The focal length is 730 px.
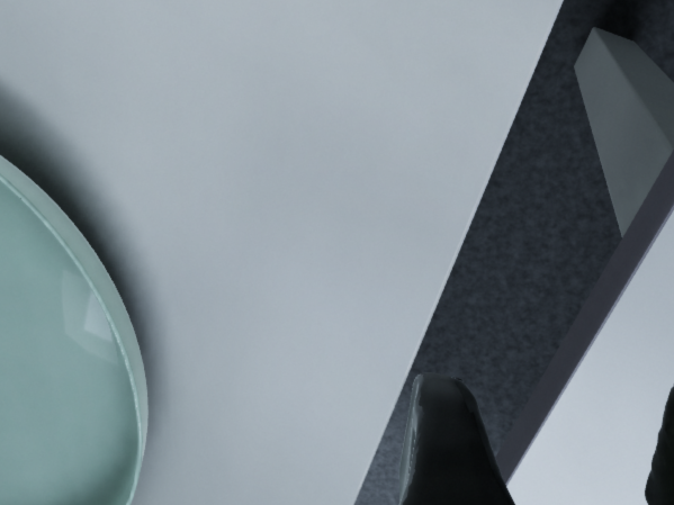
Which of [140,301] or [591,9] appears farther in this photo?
[591,9]

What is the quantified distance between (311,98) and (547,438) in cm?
11.8

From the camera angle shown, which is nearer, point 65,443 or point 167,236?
point 167,236

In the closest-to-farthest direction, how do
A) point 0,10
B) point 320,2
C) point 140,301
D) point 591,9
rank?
point 320,2 → point 0,10 → point 140,301 → point 591,9

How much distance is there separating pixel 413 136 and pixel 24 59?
11.4 cm

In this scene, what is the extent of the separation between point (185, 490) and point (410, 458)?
0.173 m

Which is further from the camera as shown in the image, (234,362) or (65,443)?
(65,443)

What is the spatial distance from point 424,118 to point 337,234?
0.041m

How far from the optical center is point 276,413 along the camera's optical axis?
0.233 m

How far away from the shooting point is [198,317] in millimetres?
227

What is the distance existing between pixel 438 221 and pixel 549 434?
72mm

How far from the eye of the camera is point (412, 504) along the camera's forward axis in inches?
3.00

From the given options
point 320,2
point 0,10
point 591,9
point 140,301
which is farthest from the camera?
point 591,9

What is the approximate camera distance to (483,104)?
181mm

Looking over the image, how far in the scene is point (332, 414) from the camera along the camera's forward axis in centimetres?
22.8

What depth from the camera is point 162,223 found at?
0.217 m

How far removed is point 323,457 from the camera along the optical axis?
235 millimetres

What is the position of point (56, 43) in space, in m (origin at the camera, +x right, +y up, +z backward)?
(-0.079, 0.059, -0.203)

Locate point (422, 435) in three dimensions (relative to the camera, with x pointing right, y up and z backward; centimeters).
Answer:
(1.1, -2.3, -9.3)

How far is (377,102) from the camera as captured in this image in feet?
0.615

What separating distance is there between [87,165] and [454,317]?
2.845ft

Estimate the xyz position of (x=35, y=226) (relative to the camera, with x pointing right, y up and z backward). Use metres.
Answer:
(-0.094, 0.008, -0.225)

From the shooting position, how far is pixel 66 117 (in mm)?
211
